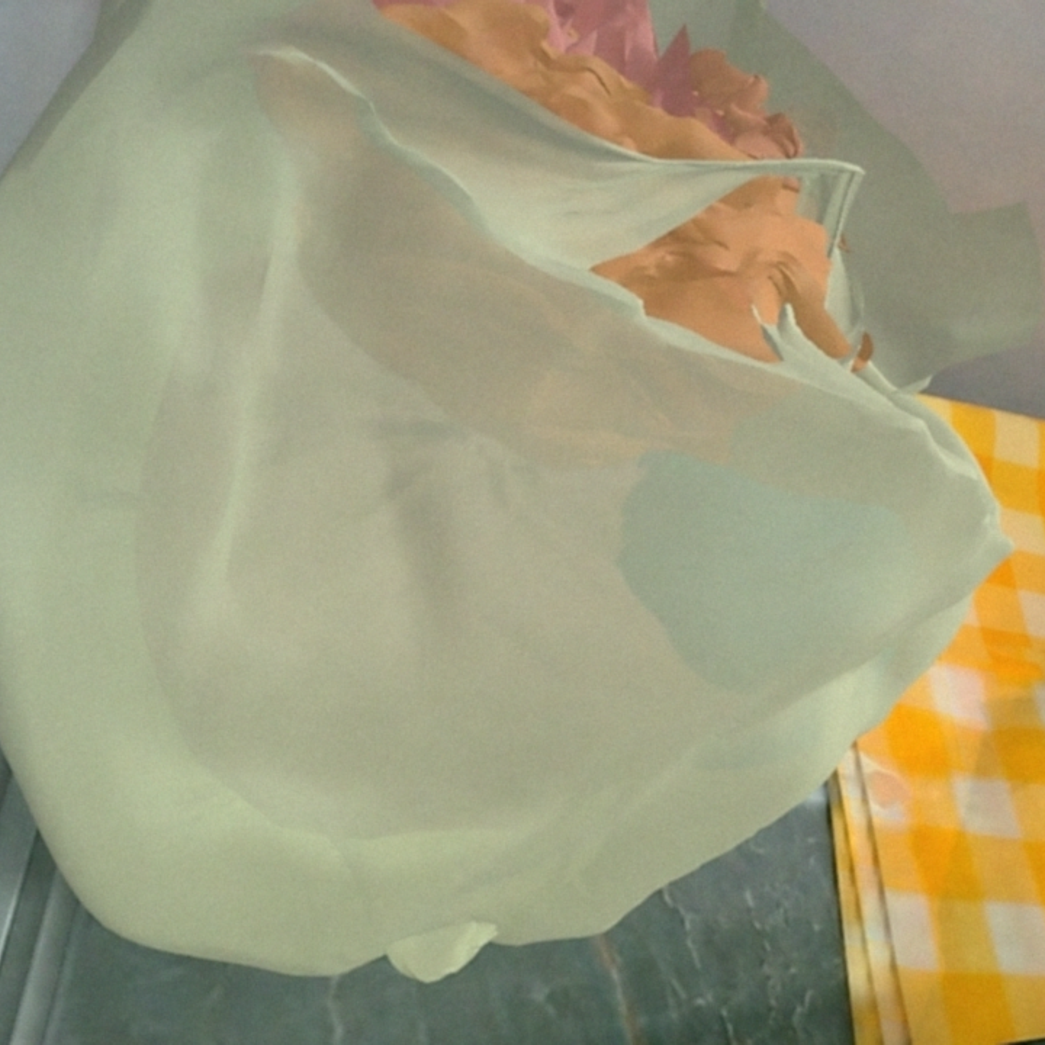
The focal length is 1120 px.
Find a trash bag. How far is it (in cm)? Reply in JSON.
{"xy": [399, 491], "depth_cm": 24.2}
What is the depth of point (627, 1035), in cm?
34.3
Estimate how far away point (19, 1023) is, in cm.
30.5
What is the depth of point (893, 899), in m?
0.395
